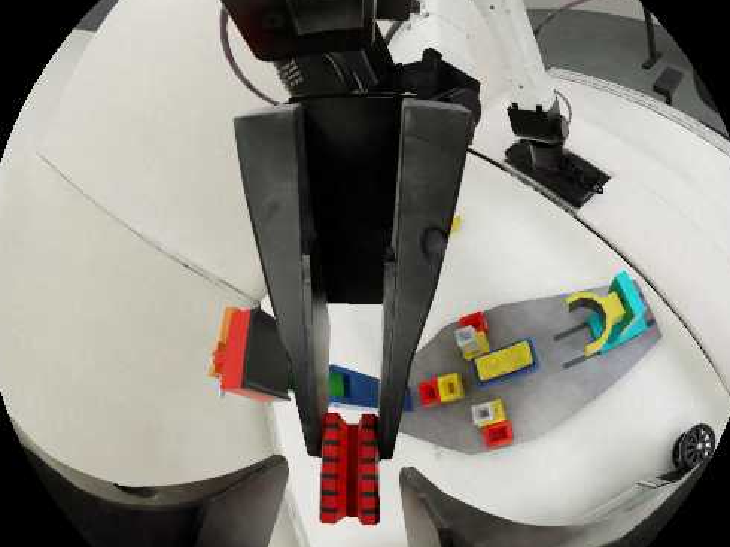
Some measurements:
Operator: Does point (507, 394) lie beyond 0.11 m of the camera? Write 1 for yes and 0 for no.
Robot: 1
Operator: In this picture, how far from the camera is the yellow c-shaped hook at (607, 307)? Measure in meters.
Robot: 0.174 m
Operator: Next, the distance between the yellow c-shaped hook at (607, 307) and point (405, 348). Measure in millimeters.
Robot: 232 mm
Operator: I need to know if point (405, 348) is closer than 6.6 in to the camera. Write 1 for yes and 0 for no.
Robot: 1
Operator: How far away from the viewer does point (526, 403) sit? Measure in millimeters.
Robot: 264 mm
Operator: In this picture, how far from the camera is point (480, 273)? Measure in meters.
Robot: 0.408 m
